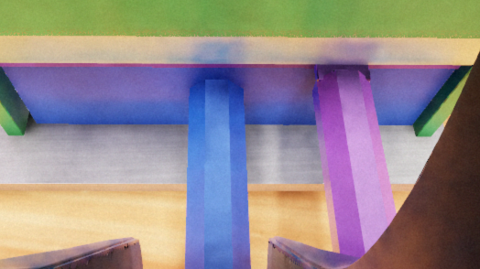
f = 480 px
Quick check: fingertips to point column 213, row 148, along the approach axis, how far? Reply in plain English.
It's 27 mm.
to point at point column 209, row 123 how must the gripper move in left right and up down
Reply in plain English.
Slide 4 mm right and 11 mm up.
Compute the up-down displacement of point column 213, row 148 from the gripper's pointing axis in the end effector's frame. Reply in plain English.
Just 6 mm up.
